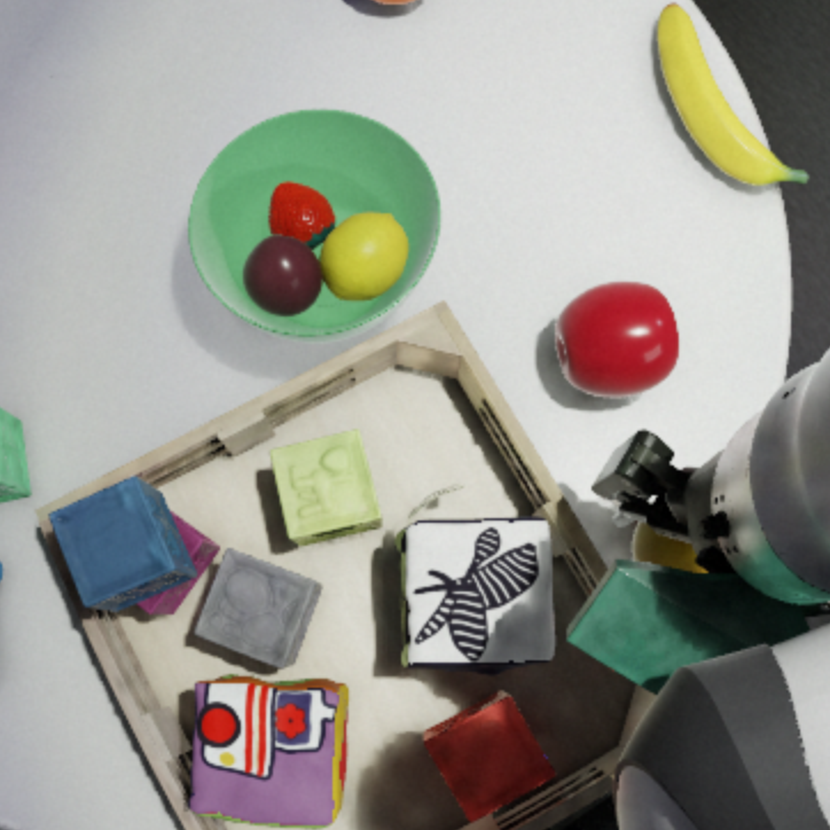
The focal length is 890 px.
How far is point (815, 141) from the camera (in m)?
1.86
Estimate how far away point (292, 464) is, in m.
0.50
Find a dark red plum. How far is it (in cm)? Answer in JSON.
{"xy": [283, 276], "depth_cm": 53.8}
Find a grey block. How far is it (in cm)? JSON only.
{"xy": [248, 615], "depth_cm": 46.5}
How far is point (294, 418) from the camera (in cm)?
56.0
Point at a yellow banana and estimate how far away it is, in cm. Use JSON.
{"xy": [675, 28], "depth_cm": 64.2}
